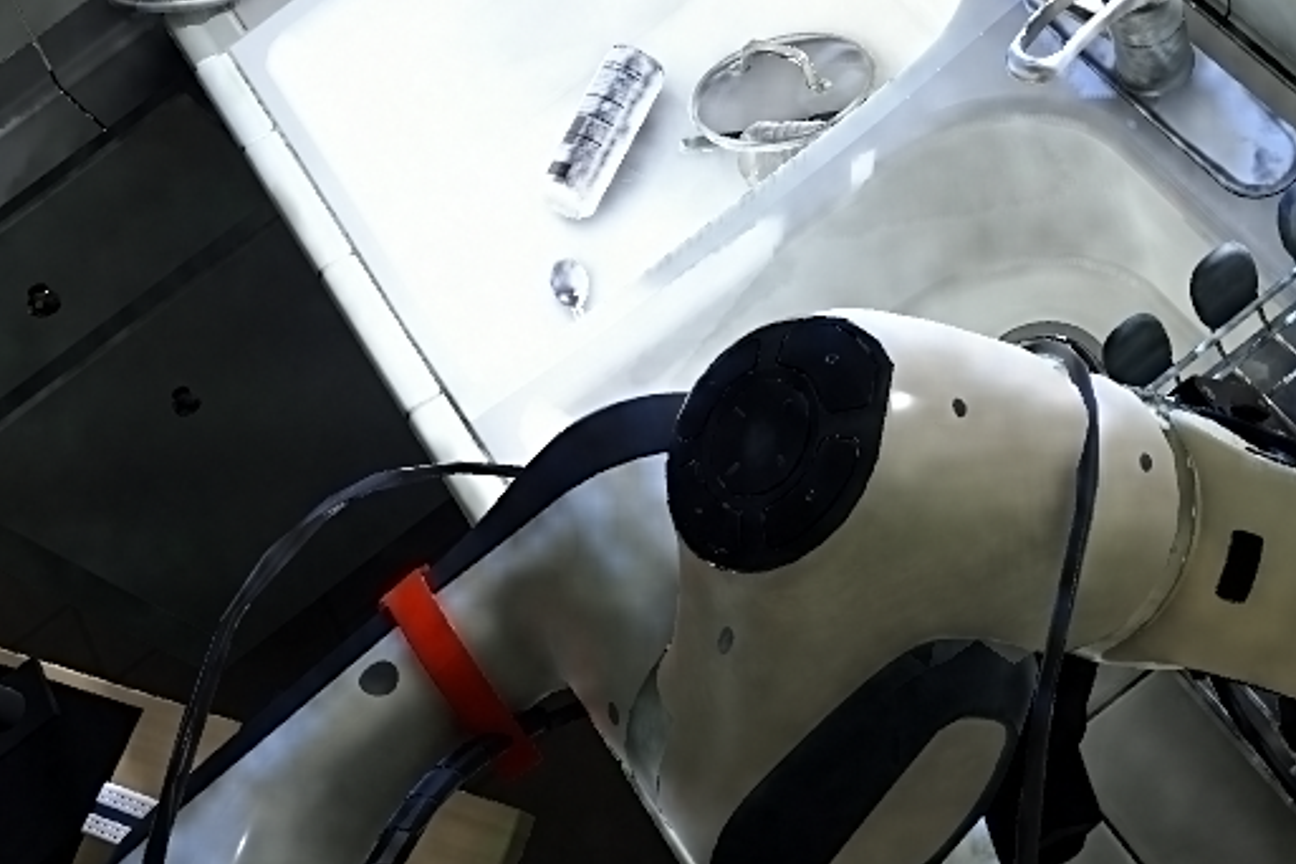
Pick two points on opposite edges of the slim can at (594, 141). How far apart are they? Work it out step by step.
True span: about 16.4 cm
Edges: (556, 212), (644, 50)
Span in pixels = sqrt((644 - 556)^2 + (212 - 50)^2) = 184 px
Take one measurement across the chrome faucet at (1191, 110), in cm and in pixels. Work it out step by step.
True span: about 5.8 cm
Edges: (1167, 138), (1225, 73)
Span in pixels = sqrt((1225 - 1167)^2 + (138 - 73)^2) = 87 px
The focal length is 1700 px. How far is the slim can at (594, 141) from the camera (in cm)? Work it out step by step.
Depth = focal length * true span / span in pixels = 1700 * 16.4 / 184 = 151.5 cm
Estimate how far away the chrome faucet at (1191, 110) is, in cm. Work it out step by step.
Depth = focal length * true span / span in pixels = 1700 * 5.8 / 87 = 113.3 cm
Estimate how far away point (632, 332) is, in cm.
115.7
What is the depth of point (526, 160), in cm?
157.0
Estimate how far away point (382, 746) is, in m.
0.520
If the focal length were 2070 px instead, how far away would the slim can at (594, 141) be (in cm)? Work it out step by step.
Depth = focal length * true span / span in pixels = 2070 * 16.4 / 184 = 184.5 cm
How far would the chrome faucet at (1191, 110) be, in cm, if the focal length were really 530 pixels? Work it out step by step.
Depth = focal length * true span / span in pixels = 530 * 5.8 / 87 = 35.3 cm
